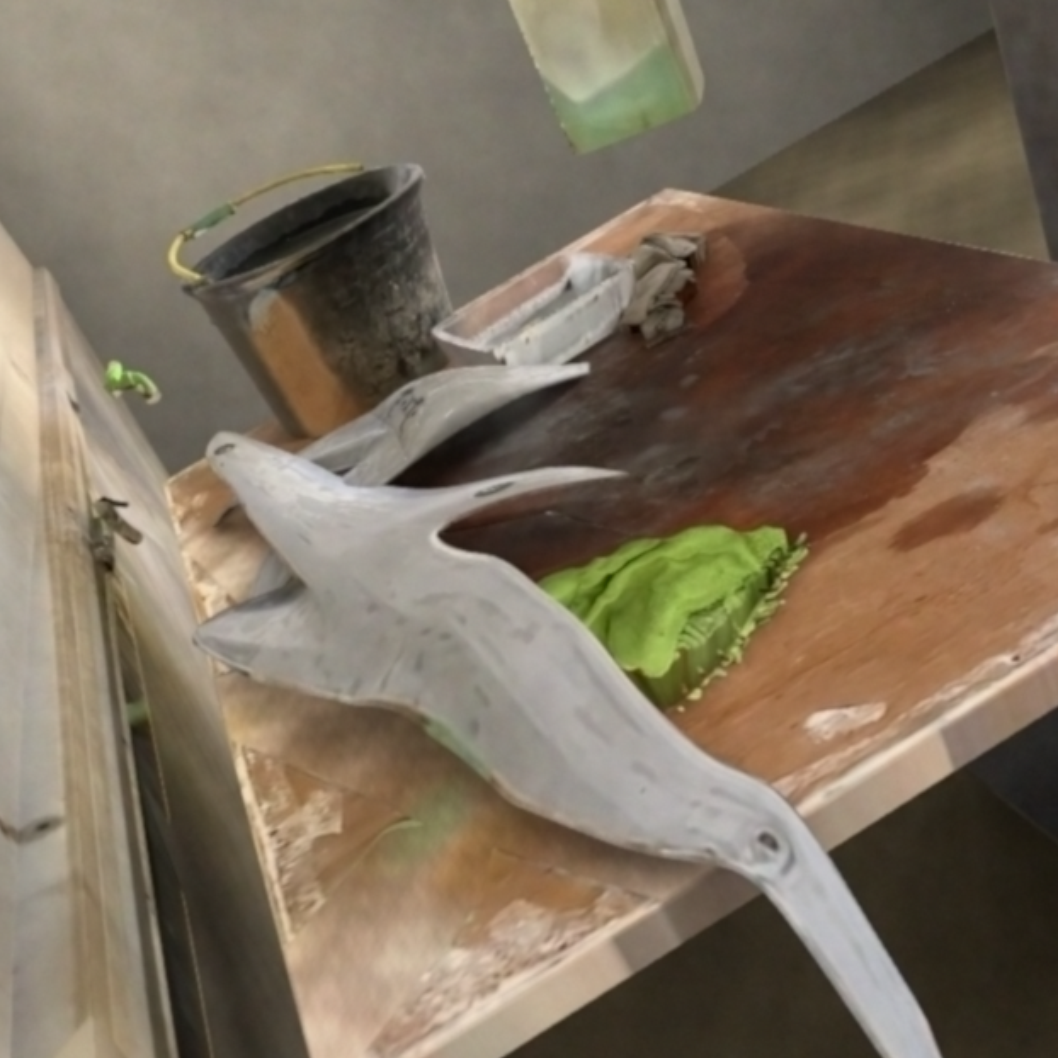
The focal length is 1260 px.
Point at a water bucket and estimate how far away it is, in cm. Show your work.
Pixel: (327, 291)
Edge pixels: (226, 343), (432, 240)
Size in pixels = sqrt((432 - 226)^2 + (343 - 240)^2) = 230 px
Real size: about 24.1 cm
Depth = focal length * real size / size in pixels = 1260 * 24.1 / 230 = 132.0 cm
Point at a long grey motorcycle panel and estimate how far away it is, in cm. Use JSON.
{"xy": [431, 654], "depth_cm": 76.7}
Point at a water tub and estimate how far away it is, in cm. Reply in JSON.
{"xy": [567, 293], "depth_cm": 133.6}
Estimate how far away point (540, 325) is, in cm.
117.8
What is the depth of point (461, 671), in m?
0.742
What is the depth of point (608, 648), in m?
0.737
